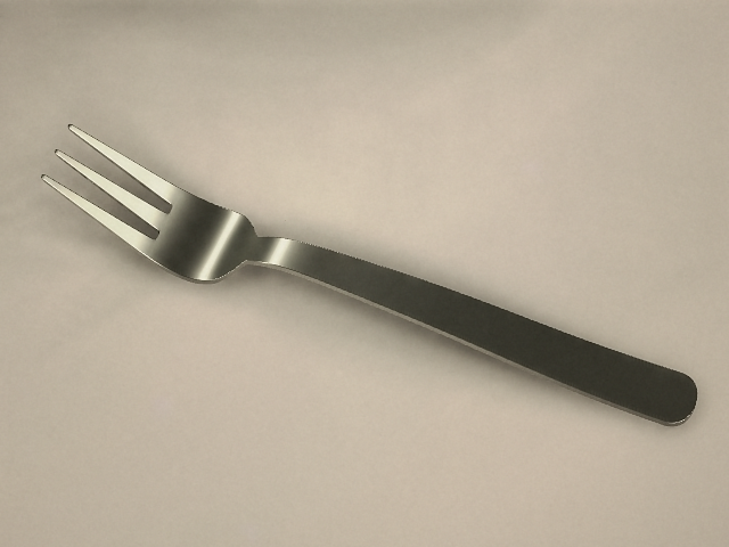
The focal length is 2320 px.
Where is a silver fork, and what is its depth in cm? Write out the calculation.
Pixel: (206, 239)
Edges: (103, 192), (678, 426)
Span in pixels = √((678 − 103)² + (426 − 192)²) = 621 px
True span ≈ 17.1 cm
Distance from the camera = focal length × true span / span in pixels = 2320 × 17.1 / 621 = 63.9 cm
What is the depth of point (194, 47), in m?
0.69
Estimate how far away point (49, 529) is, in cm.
60.8
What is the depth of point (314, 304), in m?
0.64
